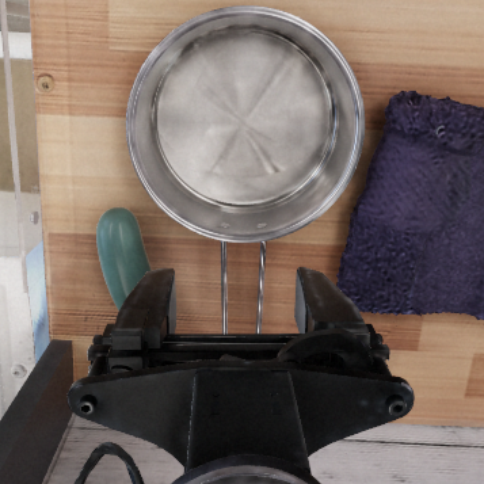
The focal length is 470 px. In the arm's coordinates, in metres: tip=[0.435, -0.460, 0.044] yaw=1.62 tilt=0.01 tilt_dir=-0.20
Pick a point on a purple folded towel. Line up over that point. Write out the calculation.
Purple folded towel: pixel (427, 199)
Where the gripper would land: (235, 254)
Gap right in the picture ≈ 0.091 m
Gap up in the picture ≈ 0.034 m
Picture right, in the arm's axes = (cos(yaw), sin(yaw)) = (cos(1.62), sin(1.62)) = (-0.049, 0.999)
Picture up, in the arm's axes = (-sin(yaw), cos(yaw)) = (-0.999, -0.049)
Move = gap right · picture right + gap up · picture up = 0.091 · (-0.049, 0.999) + 0.034 · (-0.999, -0.049) = (-0.038, 0.089) m
Goal = tip + move = (0.435, -0.460) + (-0.038, 0.089) = (0.397, -0.371) m
Distance to move = √((-0.038)² + 0.089²) = 0.097 m
Already lined up (within 0.02 m)? 0.097 ≥ 0.02, so no
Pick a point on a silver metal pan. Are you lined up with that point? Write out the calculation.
Silver metal pan: pixel (209, 141)
Where the gripper would land: (235, 254)
Gap right in the picture ≈ -0.012 m
Gap up in the picture ≈ 0.060 m
Picture right, in the arm's axes = (cos(yaw), sin(yaw)) = (cos(1.62), sin(1.62)) = (-0.049, 0.999)
Picture up, in the arm's axes = (-sin(yaw), cos(yaw)) = (-0.999, -0.049)
Move = gap right · picture right + gap up · picture up = -0.012 · (-0.049, 0.999) + 0.060 · (-0.999, -0.049) = (-0.059, -0.015) m
Goal = tip + move = (0.435, -0.460) + (-0.059, -0.015) = (0.376, -0.475) m
Distance to move = √((-0.059)² + (-0.015)²) = 0.061 m
Lined up (within 0.02 m)? 0.061 ≥ 0.02, so no
